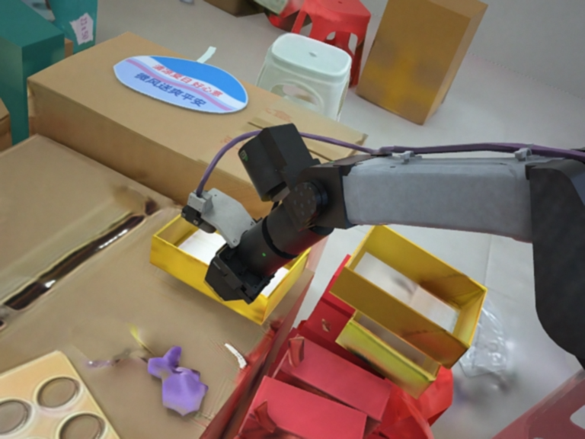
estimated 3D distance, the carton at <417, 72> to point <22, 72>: 1372 millimeters.
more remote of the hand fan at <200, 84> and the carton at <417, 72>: The carton.
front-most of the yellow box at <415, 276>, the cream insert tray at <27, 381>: The cream insert tray.
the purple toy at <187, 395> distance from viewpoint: 640 millimeters.
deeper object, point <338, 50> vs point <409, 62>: Point <409, 62>.
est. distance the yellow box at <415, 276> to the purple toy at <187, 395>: 346 millimeters.
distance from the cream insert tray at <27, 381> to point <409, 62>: 1787 millimeters.
